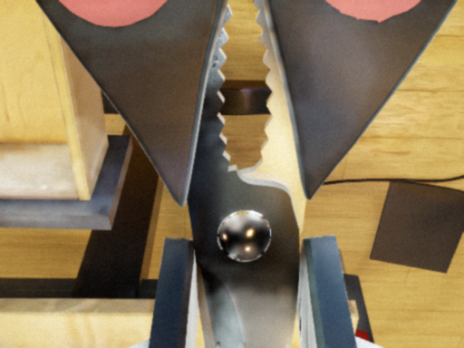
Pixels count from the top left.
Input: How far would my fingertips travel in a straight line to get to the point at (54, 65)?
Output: ~40.1 cm
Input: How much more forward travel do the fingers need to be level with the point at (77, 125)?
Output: ~32.5 cm
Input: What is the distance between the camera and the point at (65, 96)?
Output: ~48.8 cm
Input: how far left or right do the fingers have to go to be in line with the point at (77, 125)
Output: left 15.5 cm
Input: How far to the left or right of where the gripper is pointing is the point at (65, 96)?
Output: left 15.9 cm
